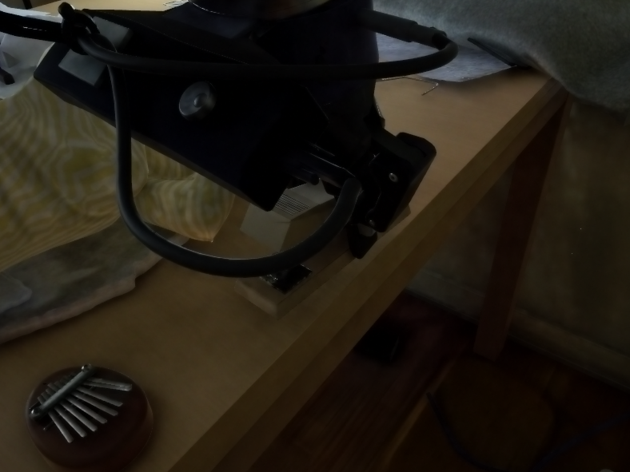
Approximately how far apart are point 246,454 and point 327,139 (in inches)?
8.91

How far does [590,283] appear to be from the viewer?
1075 mm

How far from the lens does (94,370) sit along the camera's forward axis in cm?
28.9

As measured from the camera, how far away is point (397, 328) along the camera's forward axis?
1302 mm

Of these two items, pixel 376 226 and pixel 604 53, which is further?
pixel 604 53

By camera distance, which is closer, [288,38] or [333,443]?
[288,38]

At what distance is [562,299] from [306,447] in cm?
62.3

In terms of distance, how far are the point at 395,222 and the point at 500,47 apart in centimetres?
38.3

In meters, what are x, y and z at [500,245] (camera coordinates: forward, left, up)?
(1.033, -0.360, -0.019)

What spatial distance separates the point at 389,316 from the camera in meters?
1.334

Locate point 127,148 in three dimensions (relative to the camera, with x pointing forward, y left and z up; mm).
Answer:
(174, 62, 29)

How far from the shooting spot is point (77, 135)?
34.0cm

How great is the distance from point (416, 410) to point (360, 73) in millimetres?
1071

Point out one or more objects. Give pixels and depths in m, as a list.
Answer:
- small wooden kalimba (86, 445): 0.258 m

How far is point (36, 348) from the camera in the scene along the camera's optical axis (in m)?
0.332

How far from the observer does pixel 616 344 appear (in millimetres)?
1114

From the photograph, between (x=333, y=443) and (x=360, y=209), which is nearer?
(x=360, y=209)

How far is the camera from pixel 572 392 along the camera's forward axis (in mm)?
1144
